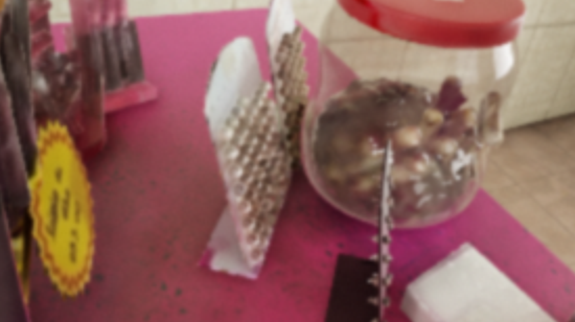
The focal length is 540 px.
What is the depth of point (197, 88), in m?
0.492
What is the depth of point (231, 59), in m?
0.303
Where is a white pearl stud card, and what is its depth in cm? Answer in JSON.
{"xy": [260, 191], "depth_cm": 33.7}
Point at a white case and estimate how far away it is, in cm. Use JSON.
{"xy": [465, 287], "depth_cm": 31.1}
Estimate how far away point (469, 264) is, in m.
0.326
